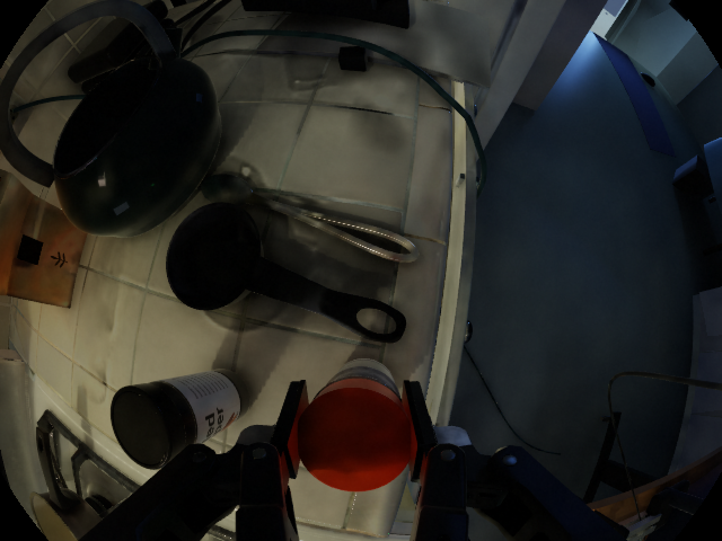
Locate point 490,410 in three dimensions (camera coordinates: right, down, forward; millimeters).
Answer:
(552, 600, 1029)

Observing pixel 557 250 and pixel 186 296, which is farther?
pixel 557 250

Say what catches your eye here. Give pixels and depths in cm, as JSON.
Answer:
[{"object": "grate", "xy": [105, 466], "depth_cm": 17.3}, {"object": "spice bottle", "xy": [211, 410], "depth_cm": 13.5}, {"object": "black kitchen utensil", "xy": [212, 242], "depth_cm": 22.2}, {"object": "dark kettle", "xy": [115, 170], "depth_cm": 14.7}]

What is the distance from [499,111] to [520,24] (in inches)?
10.68

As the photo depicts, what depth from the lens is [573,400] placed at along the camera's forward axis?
1.02 m

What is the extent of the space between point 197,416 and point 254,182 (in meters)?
0.20

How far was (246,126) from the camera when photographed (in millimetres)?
252

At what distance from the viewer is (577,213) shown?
1.23m

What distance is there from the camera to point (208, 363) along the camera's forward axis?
0.663ft

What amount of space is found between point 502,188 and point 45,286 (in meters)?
1.56

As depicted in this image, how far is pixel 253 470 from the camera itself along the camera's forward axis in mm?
62

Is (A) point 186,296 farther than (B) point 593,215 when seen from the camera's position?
No

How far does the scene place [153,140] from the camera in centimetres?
15.8

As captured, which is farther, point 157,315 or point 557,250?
point 557,250

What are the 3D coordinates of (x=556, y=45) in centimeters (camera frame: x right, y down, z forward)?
(101.4, -116.6, 89.2)

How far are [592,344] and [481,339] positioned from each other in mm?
684

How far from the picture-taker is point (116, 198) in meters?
0.16

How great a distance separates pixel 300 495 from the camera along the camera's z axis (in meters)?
0.18
